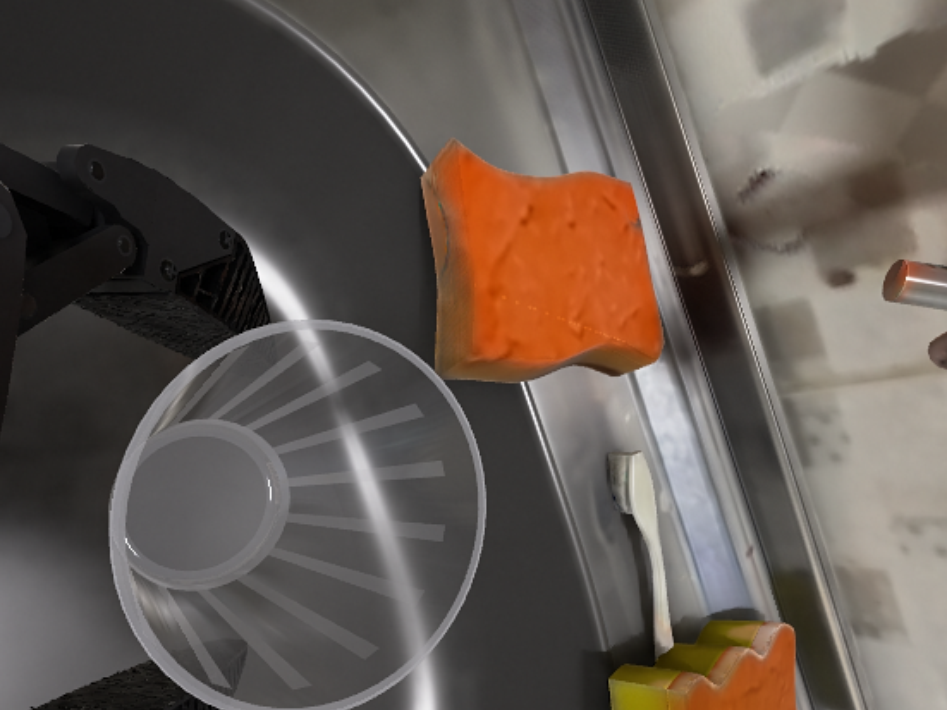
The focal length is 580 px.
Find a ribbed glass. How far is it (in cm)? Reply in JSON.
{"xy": [291, 514], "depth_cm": 24.2}
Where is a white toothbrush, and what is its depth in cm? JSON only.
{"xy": [629, 482], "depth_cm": 22.4}
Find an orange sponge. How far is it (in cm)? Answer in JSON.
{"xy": [528, 299], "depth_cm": 19.3}
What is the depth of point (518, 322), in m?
0.188
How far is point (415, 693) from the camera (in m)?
0.282
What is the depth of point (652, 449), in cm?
26.0
